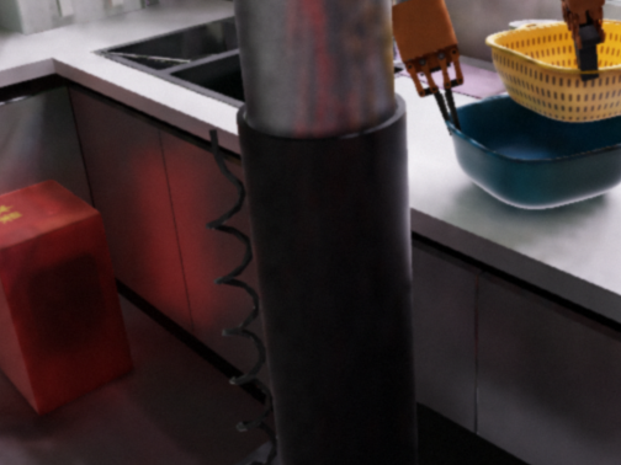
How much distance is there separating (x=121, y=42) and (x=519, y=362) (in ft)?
4.53

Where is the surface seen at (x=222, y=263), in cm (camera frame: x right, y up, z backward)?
(-18.3, -6.4, -174.5)

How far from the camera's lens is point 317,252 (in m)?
0.73

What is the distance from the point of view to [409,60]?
1.16 m

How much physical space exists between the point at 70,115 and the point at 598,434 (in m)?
1.51

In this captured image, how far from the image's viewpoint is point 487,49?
1.71m

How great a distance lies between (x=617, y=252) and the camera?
1.00 meters

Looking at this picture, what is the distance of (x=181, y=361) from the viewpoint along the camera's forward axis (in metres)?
2.06

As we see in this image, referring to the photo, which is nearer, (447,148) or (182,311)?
(447,148)

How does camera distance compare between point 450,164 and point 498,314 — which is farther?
point 450,164

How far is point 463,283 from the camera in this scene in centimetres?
116.6

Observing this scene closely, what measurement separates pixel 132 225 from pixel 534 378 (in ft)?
3.97

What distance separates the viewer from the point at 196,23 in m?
2.19

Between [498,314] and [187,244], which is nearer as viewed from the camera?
[498,314]

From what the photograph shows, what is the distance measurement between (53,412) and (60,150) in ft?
2.09

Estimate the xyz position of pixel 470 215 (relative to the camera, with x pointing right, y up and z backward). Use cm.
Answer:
(22.3, 2.3, -112.3)

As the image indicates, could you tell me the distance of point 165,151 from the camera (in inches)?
69.21
